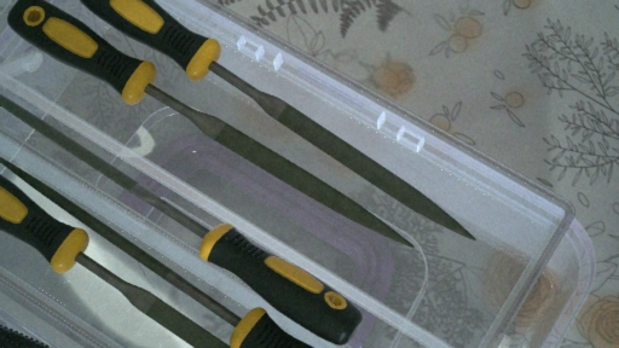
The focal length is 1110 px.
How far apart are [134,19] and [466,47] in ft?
0.61

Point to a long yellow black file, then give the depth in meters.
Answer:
[145, 23], 0.409 meters

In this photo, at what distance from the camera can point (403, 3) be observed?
0.54 m

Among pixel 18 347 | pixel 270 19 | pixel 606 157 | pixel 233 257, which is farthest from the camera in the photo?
pixel 270 19

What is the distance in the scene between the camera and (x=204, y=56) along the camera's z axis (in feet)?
1.33

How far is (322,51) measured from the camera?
1.762ft

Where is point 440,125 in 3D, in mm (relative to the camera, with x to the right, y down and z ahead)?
(62, -23, 521)

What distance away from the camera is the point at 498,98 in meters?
0.52

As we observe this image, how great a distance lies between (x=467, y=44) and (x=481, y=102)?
0.03 metres

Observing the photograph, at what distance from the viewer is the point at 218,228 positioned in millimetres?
382

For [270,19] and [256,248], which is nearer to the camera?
[256,248]

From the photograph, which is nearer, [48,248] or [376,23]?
[48,248]

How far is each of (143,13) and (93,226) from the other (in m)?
0.08

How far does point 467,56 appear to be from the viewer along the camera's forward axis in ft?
1.74

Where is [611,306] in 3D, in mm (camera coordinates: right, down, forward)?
(133, 58, 489)

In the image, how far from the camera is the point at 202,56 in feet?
1.33

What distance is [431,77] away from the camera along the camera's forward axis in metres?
0.53

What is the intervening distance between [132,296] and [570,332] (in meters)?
0.20
